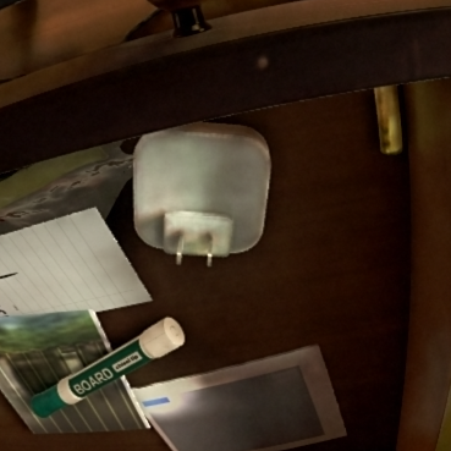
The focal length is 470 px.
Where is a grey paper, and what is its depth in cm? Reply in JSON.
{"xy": [197, 408], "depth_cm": 30.0}
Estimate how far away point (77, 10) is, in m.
0.683
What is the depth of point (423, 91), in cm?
15.4
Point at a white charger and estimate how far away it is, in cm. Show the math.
Location: (198, 187)
Edges: (133, 194), (267, 194)
Span in the image = 267 - 133 = 134 px
Actual span ≈ 5.8 cm
Distance from the camera = focal length · actual span / span in the image = 470 · 5.8 / 134 = 20.3 cm
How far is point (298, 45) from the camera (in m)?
0.113
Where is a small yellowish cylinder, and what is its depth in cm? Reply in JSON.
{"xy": [389, 106], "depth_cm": 17.4}
